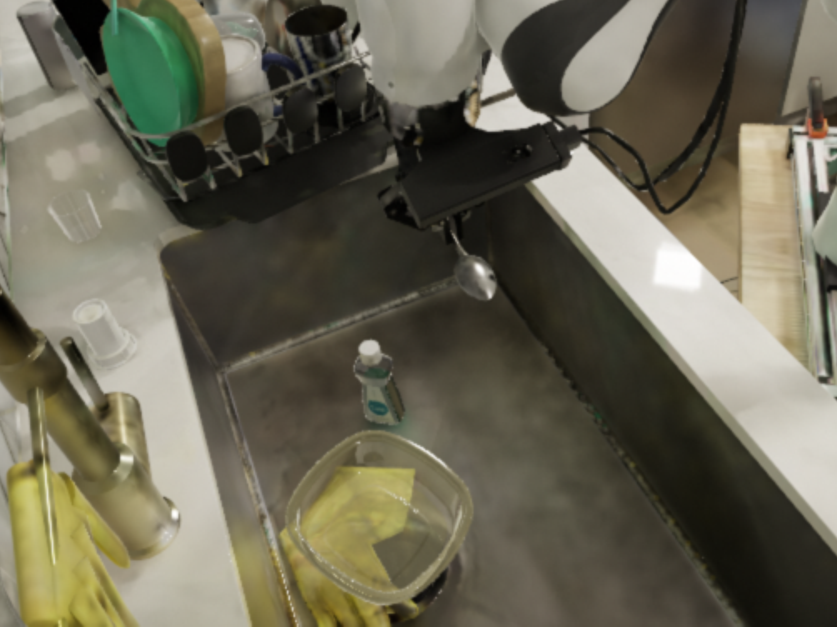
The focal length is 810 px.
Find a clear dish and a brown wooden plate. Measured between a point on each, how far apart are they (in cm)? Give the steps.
Clear dish: at (395, 511), depth ~ 87.1 cm
Brown wooden plate: at (162, 34), depth ~ 77.7 cm
Offset across the image ~ 53.2 cm
Depth offset = 87.1 - 77.7 = 9.4 cm
Distance = sqrt(offset across the image**2 + depth offset**2) = sqrt(53.2**2 + 9.4**2) = 54.0 cm
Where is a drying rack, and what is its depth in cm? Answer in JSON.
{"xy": [179, 172], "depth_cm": 79.0}
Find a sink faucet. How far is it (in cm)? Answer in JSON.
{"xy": [27, 361], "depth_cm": 46.6}
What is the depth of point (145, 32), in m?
0.792
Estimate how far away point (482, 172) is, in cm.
65.7
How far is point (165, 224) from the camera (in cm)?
89.6
